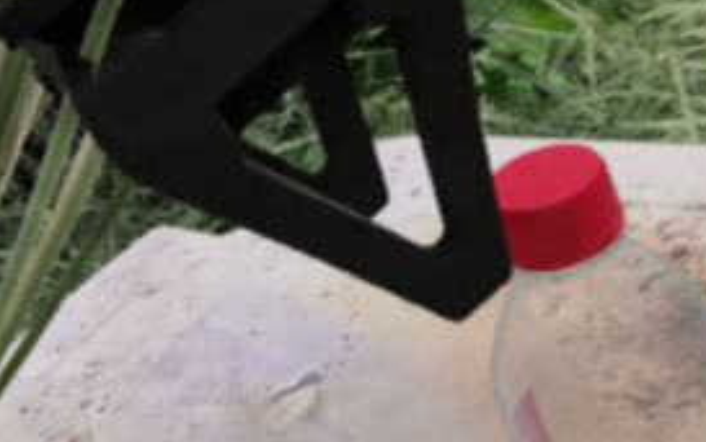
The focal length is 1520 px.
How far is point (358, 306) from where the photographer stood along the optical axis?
2.441ft

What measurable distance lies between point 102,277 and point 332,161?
1.816ft

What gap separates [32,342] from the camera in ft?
1.03

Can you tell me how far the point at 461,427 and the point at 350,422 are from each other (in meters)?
0.06

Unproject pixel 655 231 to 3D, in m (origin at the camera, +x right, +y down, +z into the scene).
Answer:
(0.137, 0.004, 0.708)

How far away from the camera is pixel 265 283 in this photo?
79.6 cm

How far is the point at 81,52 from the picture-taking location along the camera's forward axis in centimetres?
24.0

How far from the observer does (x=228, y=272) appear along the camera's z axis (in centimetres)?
81.9

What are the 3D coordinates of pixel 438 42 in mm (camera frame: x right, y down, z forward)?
(14, -30, 253)

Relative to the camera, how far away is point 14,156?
324 mm

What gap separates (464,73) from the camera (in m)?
0.26

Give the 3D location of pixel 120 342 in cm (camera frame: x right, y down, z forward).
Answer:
(-12.3, 6.4, 79.8)

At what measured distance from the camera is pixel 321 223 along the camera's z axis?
0.855 ft

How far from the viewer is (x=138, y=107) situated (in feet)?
0.77

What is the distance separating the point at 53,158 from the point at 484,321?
18.14 inches
